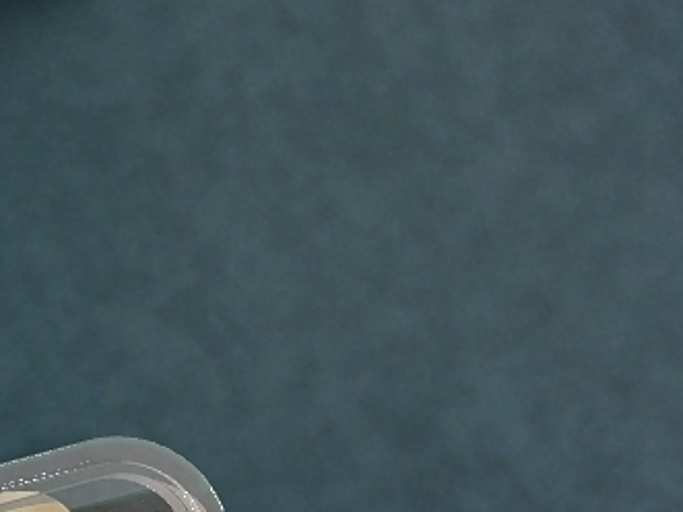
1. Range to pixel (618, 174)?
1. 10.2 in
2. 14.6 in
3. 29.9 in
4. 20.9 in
1
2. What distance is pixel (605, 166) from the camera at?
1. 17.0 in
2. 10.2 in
2
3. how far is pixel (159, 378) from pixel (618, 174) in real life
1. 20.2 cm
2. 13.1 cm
2
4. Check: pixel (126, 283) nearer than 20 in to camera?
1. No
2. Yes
2
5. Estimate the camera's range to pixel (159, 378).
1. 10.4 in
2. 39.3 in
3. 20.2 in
1
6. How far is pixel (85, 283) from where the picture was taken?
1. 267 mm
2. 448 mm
1
